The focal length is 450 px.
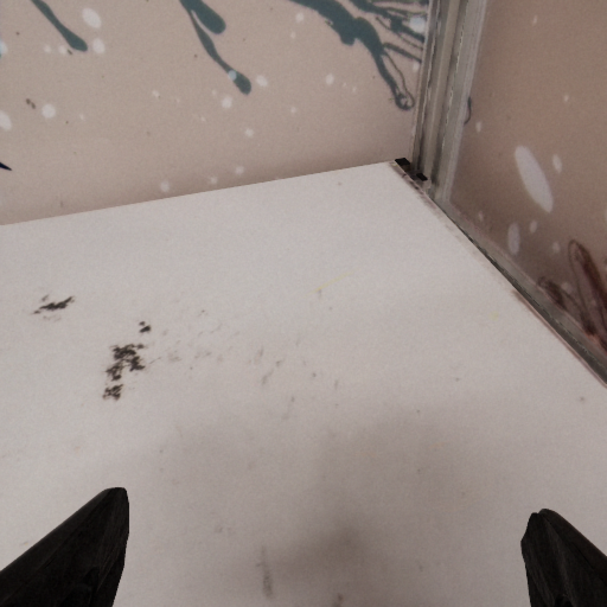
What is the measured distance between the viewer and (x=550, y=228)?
38.3cm

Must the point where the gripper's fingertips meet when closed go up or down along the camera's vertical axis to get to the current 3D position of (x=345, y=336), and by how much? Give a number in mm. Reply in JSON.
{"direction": "up", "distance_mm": 25}

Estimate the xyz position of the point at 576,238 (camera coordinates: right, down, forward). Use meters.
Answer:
(0.214, -0.051, 0.357)

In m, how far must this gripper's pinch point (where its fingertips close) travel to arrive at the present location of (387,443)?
0.165

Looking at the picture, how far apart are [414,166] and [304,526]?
0.435 m

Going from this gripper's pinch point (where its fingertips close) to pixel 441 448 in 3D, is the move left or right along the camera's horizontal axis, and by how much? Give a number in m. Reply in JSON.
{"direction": "right", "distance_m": 0.072}

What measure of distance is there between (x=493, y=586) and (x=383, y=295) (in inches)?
7.68

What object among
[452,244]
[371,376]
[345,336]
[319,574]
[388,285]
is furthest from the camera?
[452,244]

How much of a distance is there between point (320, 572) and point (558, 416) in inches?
6.30

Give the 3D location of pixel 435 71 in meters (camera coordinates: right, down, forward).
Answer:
(0.131, -0.229, 0.450)

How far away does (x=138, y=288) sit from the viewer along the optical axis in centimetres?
35.8

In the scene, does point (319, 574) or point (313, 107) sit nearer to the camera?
point (319, 574)

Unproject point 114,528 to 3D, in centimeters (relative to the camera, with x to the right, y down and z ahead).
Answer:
(-3.9, 4.6, 9.3)

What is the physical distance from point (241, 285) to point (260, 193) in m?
0.145

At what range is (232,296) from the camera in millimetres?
347

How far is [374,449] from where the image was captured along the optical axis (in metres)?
0.250

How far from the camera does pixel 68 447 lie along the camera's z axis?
256mm

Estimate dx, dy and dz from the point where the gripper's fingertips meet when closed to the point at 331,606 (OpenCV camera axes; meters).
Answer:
(0.008, 0.083, 0.100)

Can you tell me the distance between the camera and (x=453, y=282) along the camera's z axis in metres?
0.352

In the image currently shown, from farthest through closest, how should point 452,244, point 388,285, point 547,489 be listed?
point 452,244 → point 388,285 → point 547,489

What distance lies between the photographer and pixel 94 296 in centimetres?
35.3

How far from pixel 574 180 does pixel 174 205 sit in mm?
349

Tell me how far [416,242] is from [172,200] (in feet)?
0.803

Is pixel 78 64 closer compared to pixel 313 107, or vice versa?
pixel 78 64

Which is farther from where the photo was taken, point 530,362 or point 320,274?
point 320,274

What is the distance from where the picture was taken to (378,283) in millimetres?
354

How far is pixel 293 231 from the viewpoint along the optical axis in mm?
411
